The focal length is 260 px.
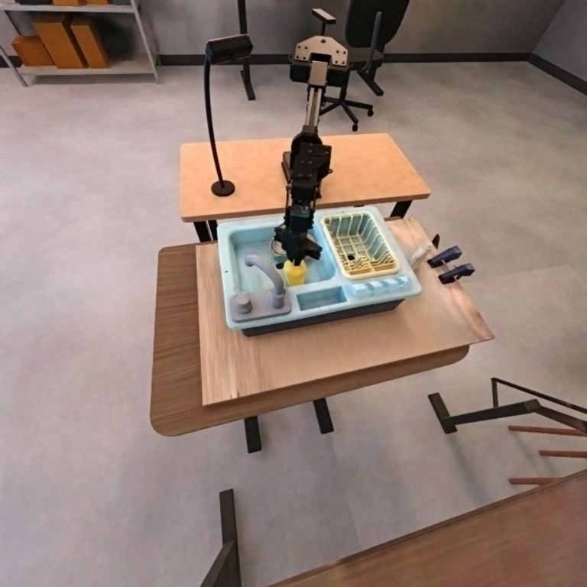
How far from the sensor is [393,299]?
512 millimetres

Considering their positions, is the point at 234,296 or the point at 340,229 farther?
the point at 340,229

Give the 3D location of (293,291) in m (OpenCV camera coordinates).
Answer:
(0.001, -0.004, 0.500)

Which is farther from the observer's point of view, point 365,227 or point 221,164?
point 221,164

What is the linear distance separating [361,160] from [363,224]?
0.419 m

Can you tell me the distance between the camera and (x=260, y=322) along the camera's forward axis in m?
0.463

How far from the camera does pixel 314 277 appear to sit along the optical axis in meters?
0.588

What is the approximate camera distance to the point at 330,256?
55.6cm

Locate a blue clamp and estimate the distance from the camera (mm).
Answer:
(449, 276), 620 mm

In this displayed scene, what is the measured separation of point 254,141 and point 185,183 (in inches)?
12.95

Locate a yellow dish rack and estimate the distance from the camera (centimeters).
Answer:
(370, 274), 52.4 centimeters

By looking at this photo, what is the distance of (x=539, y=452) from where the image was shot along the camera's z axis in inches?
42.25

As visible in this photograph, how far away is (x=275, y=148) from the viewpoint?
3.063ft

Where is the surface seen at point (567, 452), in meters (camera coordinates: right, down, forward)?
(1.021, 0.594, 0.961)

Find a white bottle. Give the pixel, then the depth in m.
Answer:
[423, 248], 0.579 m

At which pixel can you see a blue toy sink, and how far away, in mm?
(248, 257), 427 mm

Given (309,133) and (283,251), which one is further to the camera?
(283,251)

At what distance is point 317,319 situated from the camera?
527 mm

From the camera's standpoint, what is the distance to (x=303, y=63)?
1.456 ft

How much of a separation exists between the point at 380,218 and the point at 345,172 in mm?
348

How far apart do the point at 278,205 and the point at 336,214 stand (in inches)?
8.87
